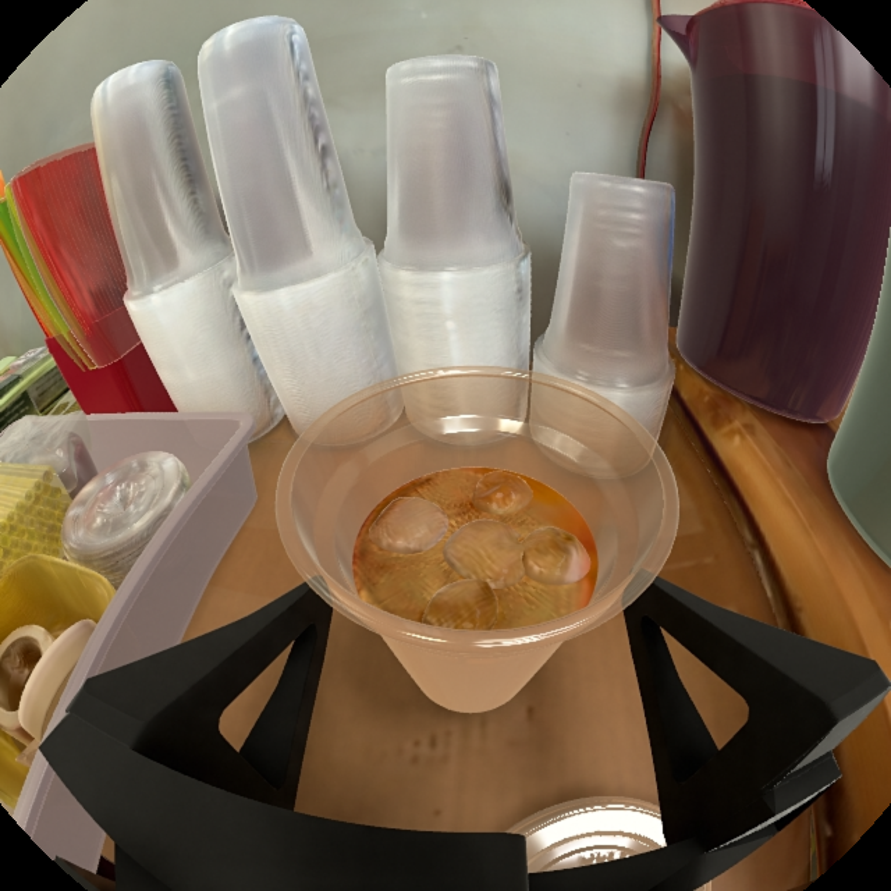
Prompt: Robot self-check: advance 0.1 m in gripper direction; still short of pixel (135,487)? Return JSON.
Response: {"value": false}

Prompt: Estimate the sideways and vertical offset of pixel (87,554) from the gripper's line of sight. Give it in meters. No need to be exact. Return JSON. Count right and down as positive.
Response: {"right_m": -0.20, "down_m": 0.03}

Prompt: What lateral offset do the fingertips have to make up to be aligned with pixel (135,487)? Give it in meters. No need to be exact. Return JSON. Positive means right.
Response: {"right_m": -0.20}

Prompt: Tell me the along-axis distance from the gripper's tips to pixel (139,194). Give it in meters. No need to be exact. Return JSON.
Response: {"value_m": 0.09}

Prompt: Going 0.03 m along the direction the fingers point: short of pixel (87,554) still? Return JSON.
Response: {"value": false}

